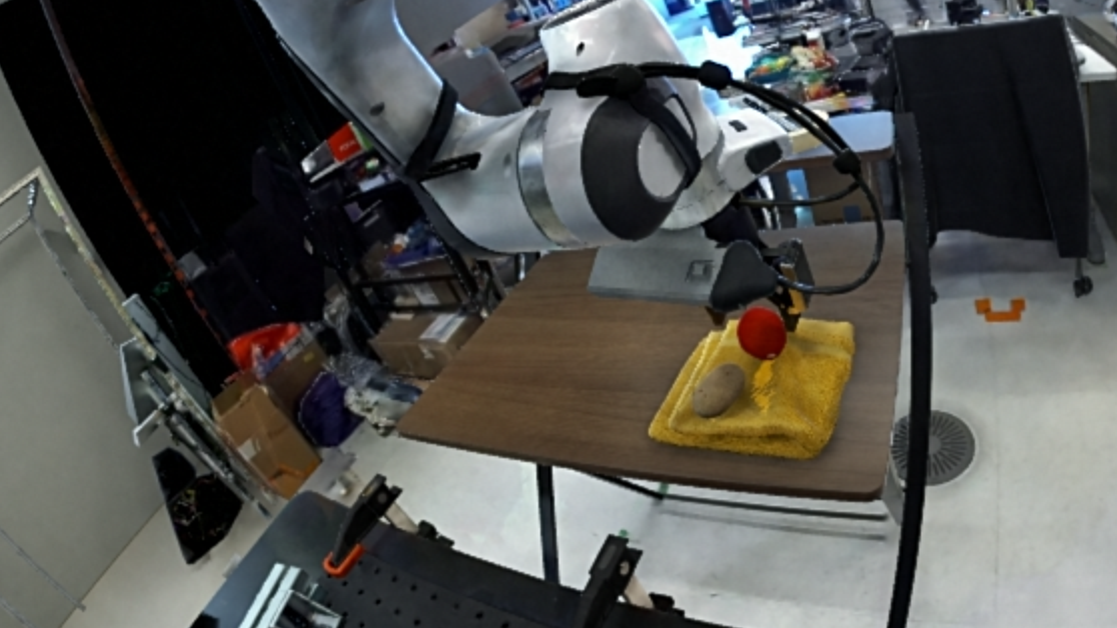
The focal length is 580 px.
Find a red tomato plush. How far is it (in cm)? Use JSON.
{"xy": [757, 339], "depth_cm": 55.0}
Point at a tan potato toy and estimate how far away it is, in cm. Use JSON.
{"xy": [707, 395], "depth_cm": 52.2}
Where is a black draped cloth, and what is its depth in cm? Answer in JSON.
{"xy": [1037, 181], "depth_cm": 116.3}
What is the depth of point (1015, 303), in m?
1.365
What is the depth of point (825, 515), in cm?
115.1
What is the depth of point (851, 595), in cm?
97.0
